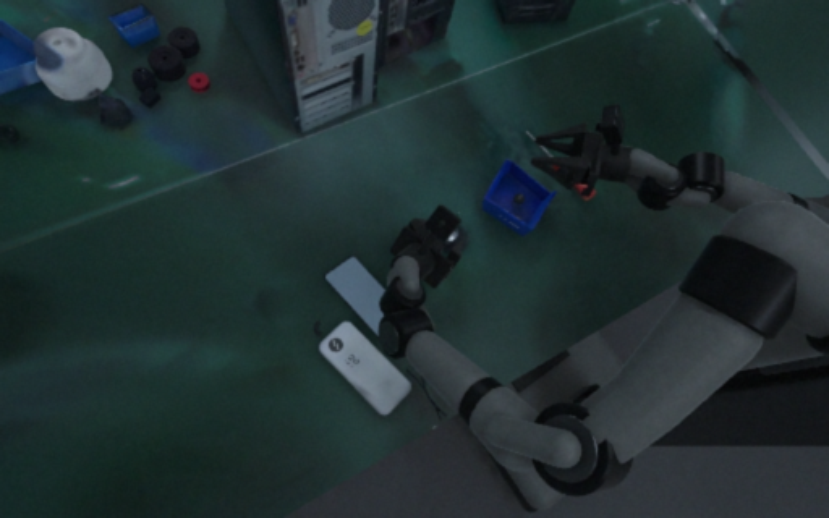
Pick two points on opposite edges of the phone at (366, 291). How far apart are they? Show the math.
Physical size ≈ 6.7 cm
Opposite edges: (349, 307), (378, 281)
Size in the image = √((378 - 349)² + (307 - 281)²) = 39 px
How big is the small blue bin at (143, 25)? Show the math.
Physical size ≈ 7.9 cm
Opposite edges: (118, 33), (153, 16)
Size in the image = √((153 - 118)² + (33 - 16)²) = 39 px
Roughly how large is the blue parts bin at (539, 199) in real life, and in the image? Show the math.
Physical size ≈ 11.4 cm
Opposite edges: (492, 182), (541, 215)
Size in the image = √((541 - 492)² + (215 - 182)²) = 59 px
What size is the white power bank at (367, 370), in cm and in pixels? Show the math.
Physical size ≈ 16.2 cm
Opposite edges: (330, 333), (399, 402)
Size in the image = √((399 - 330)² + (402 - 333)²) = 98 px
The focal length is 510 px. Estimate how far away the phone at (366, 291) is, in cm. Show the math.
Distance from the camera = focal length · physical size / size in the image = 510 · 6.7 / 39 = 87.6 cm
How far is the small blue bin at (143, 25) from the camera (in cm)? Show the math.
Distance from the camera = focal length · physical size / size in the image = 510 · 7.9 / 39 = 103.3 cm
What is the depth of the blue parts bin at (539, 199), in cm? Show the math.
Distance from the camera = focal length · physical size / size in the image = 510 · 11.4 / 59 = 98.5 cm
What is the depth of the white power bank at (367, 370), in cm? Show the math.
Distance from the camera = focal length · physical size / size in the image = 510 · 16.2 / 98 = 84.3 cm
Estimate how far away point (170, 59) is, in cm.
97.8
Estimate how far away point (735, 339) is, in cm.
43.2
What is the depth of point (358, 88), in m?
0.97
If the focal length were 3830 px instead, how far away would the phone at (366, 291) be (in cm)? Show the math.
Distance from the camera = focal length · physical size / size in the image = 3830 · 6.7 / 39 = 658.0 cm
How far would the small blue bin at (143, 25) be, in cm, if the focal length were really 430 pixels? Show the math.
Distance from the camera = focal length · physical size / size in the image = 430 · 7.9 / 39 = 87.1 cm
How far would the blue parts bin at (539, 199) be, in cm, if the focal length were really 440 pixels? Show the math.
Distance from the camera = focal length · physical size / size in the image = 440 · 11.4 / 59 = 85.0 cm
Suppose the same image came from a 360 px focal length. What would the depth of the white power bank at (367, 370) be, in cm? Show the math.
Distance from the camera = focal length · physical size / size in the image = 360 · 16.2 / 98 = 59.5 cm
